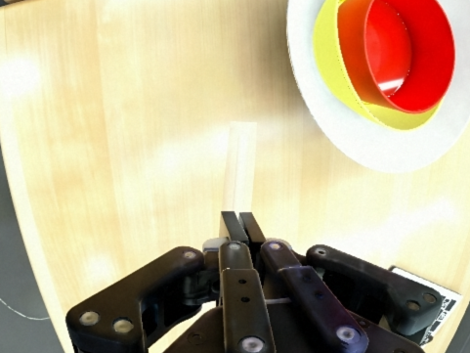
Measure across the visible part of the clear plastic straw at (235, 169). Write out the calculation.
True span ~ 1.5 cm
Opposite edges: (224, 168), (253, 171)
Apparent span = sqrt((253 - 224)**2 + (171 - 168)**2) = 29 px
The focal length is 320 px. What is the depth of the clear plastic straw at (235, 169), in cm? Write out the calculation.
Depth = focal length * true span / apparent span = 320 * 1.5 / 29 = 16.6 cm
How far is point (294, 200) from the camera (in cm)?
27.3
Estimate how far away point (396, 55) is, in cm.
20.3
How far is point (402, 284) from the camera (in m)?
0.095
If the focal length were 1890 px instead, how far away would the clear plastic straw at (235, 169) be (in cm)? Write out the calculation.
Depth = focal length * true span / apparent span = 1890 * 1.5 / 29 = 97.8 cm
